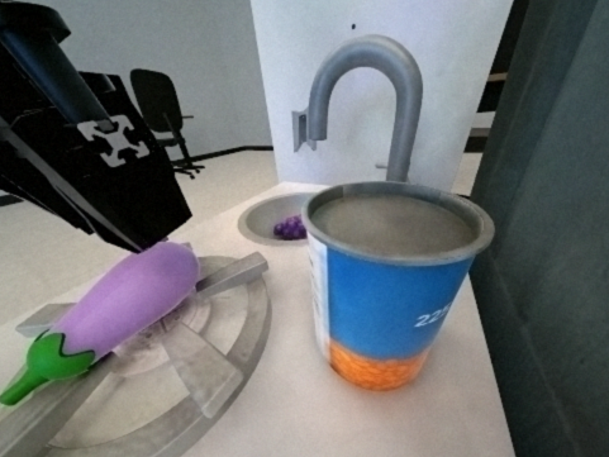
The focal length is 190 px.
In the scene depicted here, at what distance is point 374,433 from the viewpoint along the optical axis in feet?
0.248

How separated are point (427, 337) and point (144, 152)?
11.1cm

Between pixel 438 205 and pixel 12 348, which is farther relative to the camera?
pixel 12 348

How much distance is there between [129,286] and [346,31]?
34.6cm

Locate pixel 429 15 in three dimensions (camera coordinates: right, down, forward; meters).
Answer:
(0.137, -0.231, 0.201)

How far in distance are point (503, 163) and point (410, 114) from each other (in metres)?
0.208

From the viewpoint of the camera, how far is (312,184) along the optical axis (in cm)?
37.3

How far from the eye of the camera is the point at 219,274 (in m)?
0.132

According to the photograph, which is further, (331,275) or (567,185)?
(567,185)

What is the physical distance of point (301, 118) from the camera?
31.9 centimetres

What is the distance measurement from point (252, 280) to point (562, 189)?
24.8 cm

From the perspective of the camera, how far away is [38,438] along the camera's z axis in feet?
0.236

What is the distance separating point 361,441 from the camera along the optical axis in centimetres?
7.4

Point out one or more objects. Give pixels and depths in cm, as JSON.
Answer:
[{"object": "tin can", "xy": [367, 244], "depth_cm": 6.3}, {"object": "spout", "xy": [350, 50], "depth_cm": 14.6}]

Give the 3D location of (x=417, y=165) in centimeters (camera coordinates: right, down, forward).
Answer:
(16.7, -9.3, 27.1)

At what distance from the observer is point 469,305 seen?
0.392ft

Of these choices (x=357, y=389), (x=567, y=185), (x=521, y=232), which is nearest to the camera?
(x=357, y=389)

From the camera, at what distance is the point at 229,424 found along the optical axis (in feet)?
0.274
